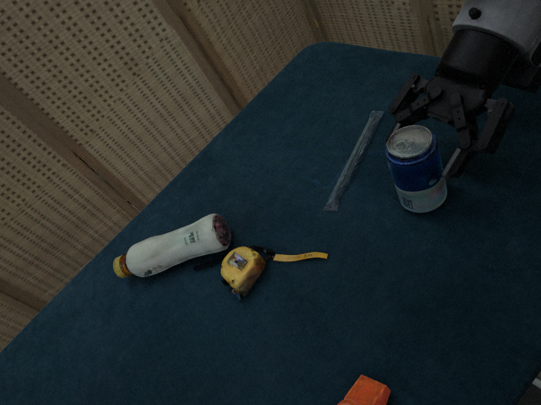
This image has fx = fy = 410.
What distance separates the yellow tape measure @ (248, 262) from the point at (135, 333)? Answer in inches. Leave out the unit.
9.3
What distance separates the thin translucent strip @ (343, 184) from the blue drink can @ (413, 176)? Answer in inches. Leave out the unit.
6.1
What distance separates the white bottle @ (168, 247) from the point at (487, 382)? Answer in inches. Leave out the unit.
18.8
What distance separates the point at (154, 339) from the point at (177, 15)? Answer in inches. Leave out the unit.
33.7
